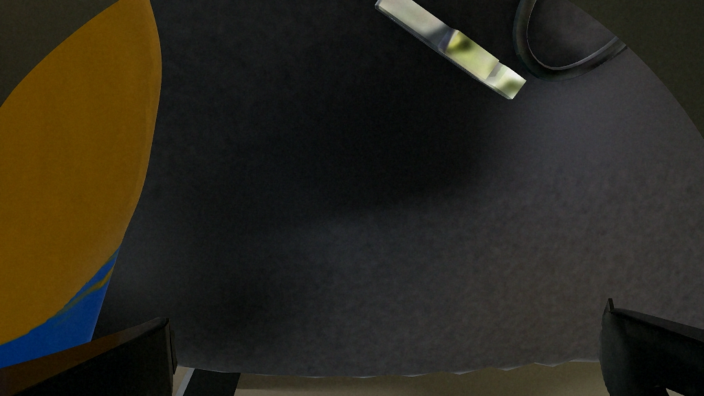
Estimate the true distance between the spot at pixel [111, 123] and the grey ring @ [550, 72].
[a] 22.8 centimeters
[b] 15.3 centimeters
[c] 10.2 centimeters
[a]
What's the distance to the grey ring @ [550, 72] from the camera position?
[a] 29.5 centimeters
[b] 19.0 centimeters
[a]
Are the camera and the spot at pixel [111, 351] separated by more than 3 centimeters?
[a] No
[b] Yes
[b]
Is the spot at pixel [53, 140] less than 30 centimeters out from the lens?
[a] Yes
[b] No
[a]
